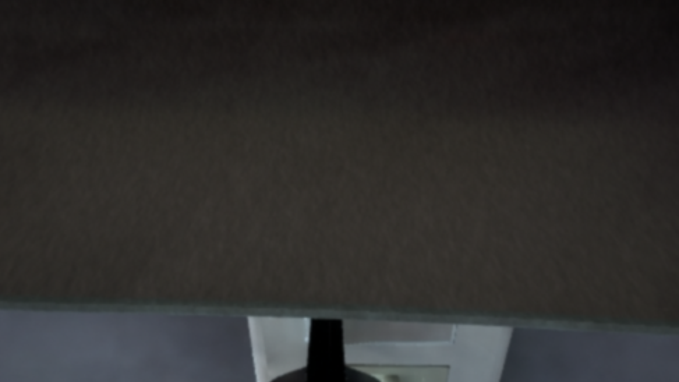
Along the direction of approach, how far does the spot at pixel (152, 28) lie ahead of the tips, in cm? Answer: 1.8 centimeters
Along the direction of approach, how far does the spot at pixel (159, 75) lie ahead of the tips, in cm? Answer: 1.1 centimeters
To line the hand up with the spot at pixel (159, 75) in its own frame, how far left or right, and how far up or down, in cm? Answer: 5.1 centimeters left; 8.9 centimeters up
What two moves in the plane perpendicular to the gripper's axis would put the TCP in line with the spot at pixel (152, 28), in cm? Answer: 5.3 centimeters left; 10.2 centimeters up
